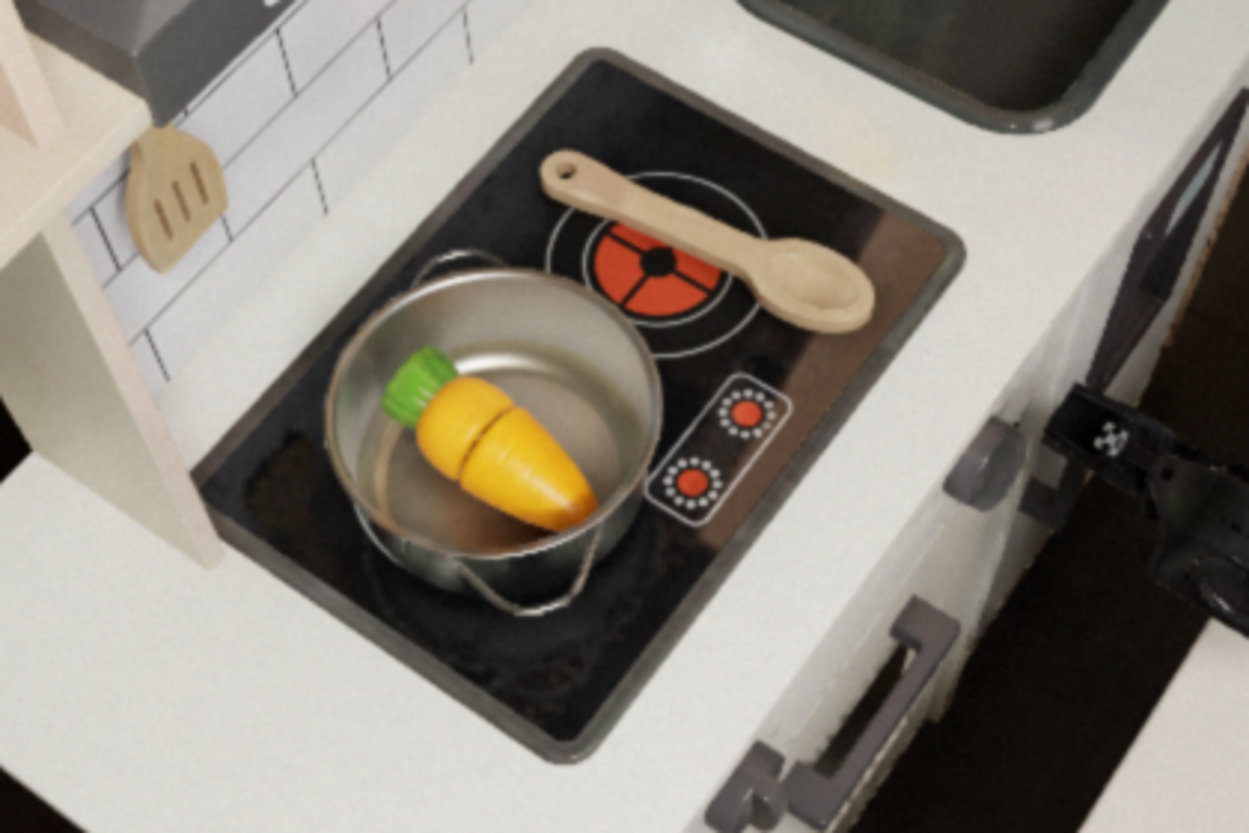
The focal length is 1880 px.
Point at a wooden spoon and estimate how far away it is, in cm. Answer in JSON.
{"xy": [801, 287], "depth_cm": 74.3}
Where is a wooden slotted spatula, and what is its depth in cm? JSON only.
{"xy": [179, 182], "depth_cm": 64.0}
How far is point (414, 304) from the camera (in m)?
0.692
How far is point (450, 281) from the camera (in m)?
0.693
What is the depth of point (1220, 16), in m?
0.816
